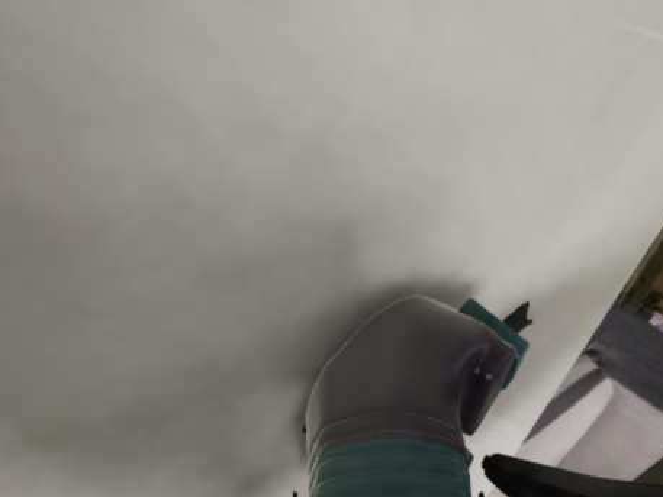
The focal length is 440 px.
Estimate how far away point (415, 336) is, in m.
0.113
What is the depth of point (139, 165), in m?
0.070
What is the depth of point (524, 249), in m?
0.163
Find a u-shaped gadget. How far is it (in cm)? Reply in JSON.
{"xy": [446, 374], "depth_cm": 10.9}
